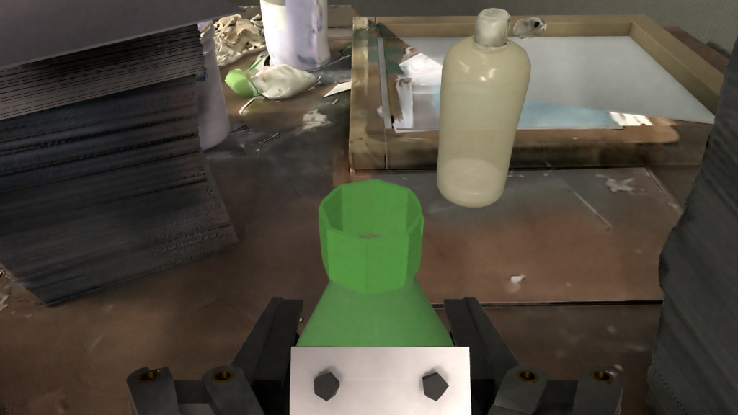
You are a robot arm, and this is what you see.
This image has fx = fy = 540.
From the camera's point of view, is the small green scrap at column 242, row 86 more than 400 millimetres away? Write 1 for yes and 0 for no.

1

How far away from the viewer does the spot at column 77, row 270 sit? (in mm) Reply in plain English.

The range from the camera to the spot at column 77, row 270 is 492 millimetres.

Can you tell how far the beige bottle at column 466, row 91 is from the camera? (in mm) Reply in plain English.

The scene depth at the beige bottle at column 466, row 91 is 507 millimetres.

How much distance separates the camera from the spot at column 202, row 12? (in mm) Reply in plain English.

In camera coordinates, the spot at column 202, row 12 has a depth of 364 millimetres.

